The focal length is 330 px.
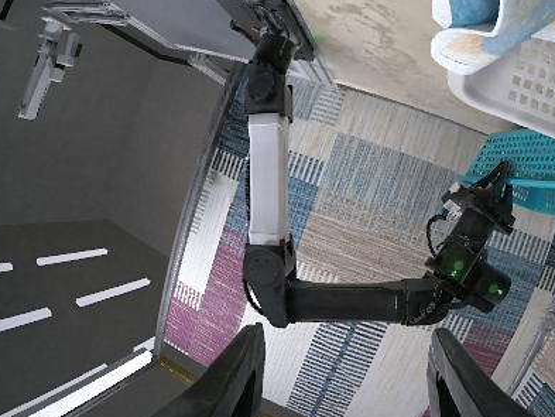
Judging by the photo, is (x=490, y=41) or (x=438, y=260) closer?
(x=490, y=41)

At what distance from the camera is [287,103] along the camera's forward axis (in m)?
0.483

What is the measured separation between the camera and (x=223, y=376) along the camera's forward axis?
0.241 feet

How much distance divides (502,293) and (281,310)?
0.333 m

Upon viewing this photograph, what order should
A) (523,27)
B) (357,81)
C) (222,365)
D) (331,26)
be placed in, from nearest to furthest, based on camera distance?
(222,365)
(523,27)
(331,26)
(357,81)

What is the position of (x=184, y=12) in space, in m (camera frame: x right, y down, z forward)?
(-0.203, -0.379, 0.555)

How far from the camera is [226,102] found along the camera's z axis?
836mm

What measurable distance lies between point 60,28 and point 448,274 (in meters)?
1.152

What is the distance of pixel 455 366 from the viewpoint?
0.223 ft

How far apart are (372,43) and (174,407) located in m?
0.482

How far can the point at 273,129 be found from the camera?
473 mm

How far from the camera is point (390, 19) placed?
32.7 cm

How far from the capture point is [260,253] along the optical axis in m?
0.472

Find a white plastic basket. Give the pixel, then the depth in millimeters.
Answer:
(473, 86), 208 millimeters

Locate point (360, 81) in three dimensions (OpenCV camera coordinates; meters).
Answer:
(0.167, -0.262, 0.621)

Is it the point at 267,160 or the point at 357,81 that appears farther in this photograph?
the point at 357,81

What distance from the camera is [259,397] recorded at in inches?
3.70

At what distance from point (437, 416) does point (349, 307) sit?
0.402 meters
